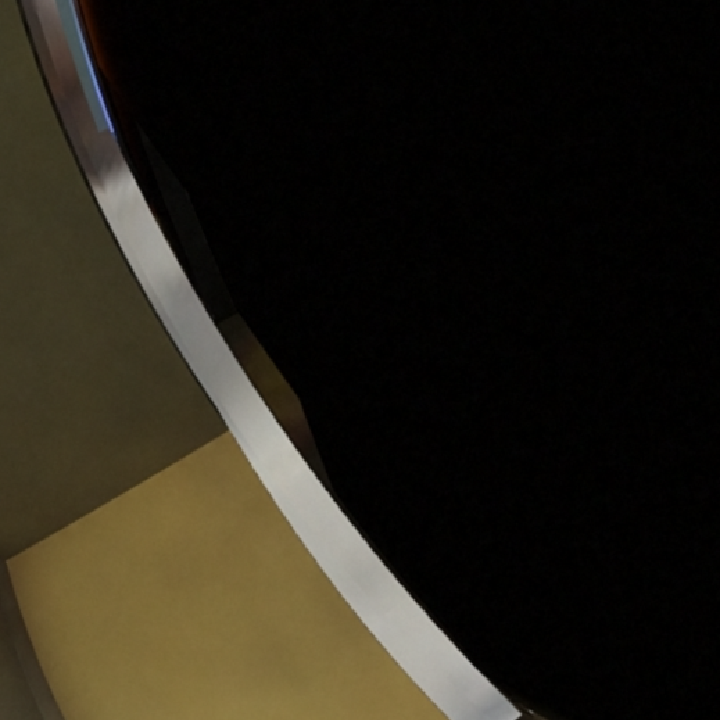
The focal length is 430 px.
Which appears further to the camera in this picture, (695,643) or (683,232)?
(695,643)

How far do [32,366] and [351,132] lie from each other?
2.881 feet

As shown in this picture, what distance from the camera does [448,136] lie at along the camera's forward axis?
0.104 m

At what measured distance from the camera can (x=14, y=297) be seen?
595mm

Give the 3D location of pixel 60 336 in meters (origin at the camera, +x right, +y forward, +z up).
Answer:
(-0.589, 0.713, 0.030)

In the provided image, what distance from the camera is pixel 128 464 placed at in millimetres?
1100

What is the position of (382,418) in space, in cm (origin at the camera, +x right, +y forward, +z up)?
(1.6, 30.5, -4.1)

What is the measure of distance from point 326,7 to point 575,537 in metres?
0.226

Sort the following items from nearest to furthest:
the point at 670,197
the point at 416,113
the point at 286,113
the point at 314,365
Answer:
the point at 670,197 < the point at 416,113 < the point at 286,113 < the point at 314,365

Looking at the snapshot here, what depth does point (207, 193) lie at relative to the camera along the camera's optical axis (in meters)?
0.423

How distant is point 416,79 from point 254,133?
0.499 ft

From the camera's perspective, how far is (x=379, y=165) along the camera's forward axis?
14.0cm

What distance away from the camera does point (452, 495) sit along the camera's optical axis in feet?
0.880

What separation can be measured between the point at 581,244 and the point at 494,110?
3.8cm

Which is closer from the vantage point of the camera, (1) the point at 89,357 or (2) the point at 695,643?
(2) the point at 695,643

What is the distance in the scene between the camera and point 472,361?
6.33 inches

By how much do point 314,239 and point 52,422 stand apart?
37.03 inches

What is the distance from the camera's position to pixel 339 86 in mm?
130

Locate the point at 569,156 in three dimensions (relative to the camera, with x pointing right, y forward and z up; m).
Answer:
(0.045, 0.078, 0.043)

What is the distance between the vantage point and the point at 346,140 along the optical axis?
14.8 cm

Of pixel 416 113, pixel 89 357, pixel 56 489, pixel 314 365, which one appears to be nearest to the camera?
pixel 416 113

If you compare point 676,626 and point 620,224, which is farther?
point 676,626

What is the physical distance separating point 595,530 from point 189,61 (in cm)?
37.9
